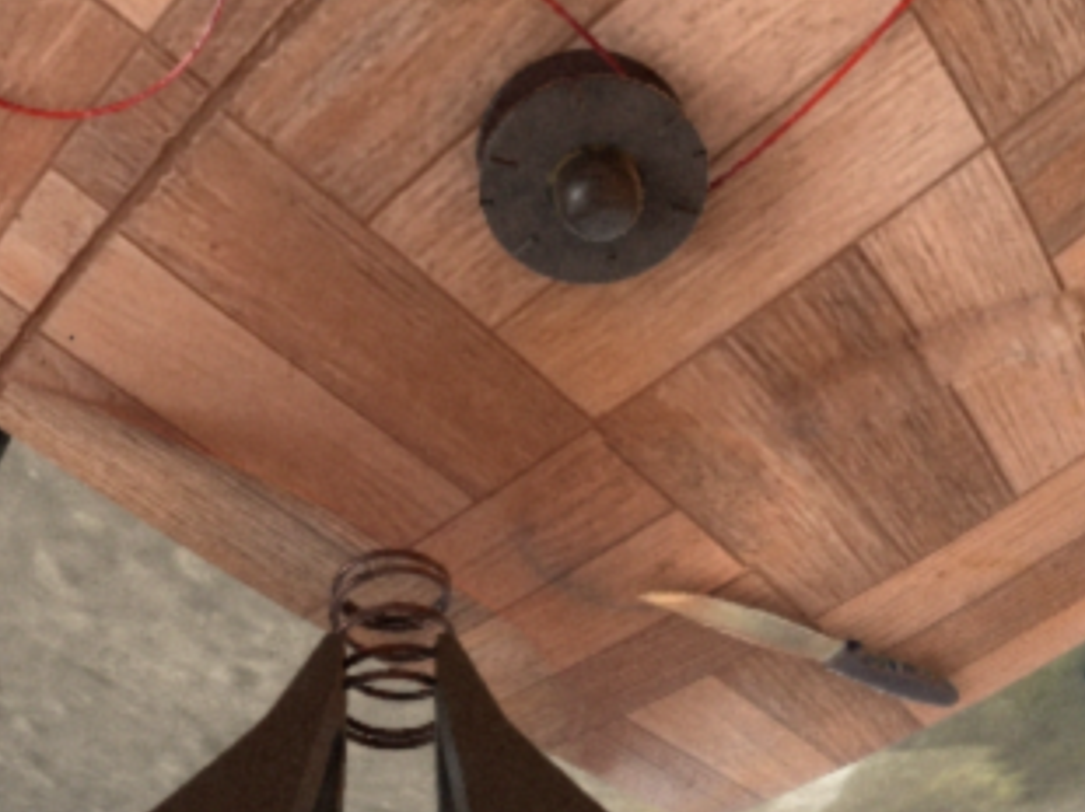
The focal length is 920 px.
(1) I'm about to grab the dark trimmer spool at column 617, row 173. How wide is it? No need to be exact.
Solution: It's about 6 centimeters across.
